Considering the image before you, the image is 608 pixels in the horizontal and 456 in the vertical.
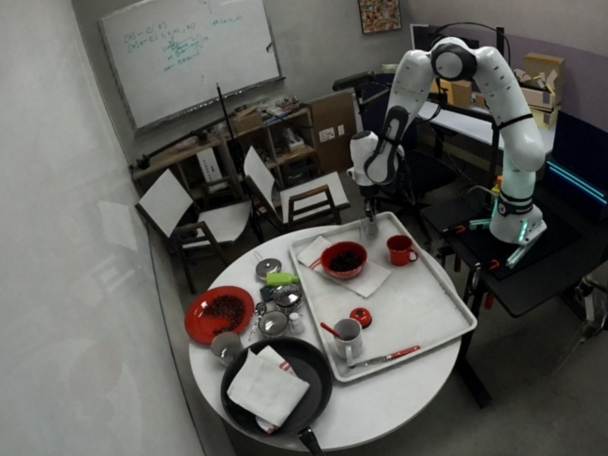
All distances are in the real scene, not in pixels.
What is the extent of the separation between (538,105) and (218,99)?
2283mm

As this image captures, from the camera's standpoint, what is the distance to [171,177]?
220.0 cm

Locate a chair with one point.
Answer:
[222,233]

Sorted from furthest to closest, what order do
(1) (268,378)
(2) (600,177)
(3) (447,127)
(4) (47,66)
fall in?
1. (3) (447,127)
2. (2) (600,177)
3. (4) (47,66)
4. (1) (268,378)

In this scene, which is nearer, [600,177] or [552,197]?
[600,177]

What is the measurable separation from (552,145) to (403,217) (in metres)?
1.240

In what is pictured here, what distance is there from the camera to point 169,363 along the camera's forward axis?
1119 millimetres

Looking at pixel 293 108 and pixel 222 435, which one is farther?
pixel 293 108

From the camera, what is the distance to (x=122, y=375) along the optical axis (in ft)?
2.198

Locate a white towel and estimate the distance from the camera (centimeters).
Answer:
(265, 376), 82.1 centimeters

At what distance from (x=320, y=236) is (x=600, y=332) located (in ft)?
5.396

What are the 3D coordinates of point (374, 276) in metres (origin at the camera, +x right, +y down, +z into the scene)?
(0.242, 0.167, 1.138)

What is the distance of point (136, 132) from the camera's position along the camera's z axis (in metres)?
2.225

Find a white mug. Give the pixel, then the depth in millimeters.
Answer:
[346,348], 851 millimeters

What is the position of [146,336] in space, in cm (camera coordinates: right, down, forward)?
(-53.0, 36.2, 101.5)

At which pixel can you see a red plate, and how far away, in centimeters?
(202, 332), 107.9 centimeters

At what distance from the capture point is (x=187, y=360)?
1.452 meters

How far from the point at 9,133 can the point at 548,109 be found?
2582 millimetres

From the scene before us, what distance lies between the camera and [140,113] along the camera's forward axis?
2.202 metres

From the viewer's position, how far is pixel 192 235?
207.5cm

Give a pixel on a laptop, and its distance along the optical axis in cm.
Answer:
[587,151], 97.0 cm

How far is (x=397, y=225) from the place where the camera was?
1309 millimetres
